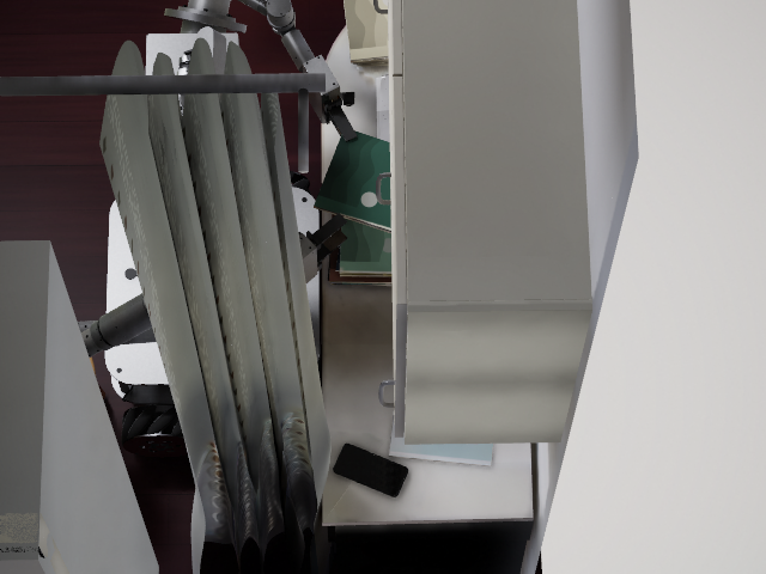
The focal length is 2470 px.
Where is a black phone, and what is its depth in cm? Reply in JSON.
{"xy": [347, 466], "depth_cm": 509.5}
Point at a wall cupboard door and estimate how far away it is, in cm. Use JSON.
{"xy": [396, 175], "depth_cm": 397.2}
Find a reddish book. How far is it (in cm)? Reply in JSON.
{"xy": [335, 278], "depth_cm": 523.5}
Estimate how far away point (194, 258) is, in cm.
405.3
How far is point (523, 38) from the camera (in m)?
4.058
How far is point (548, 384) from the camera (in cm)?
422.9
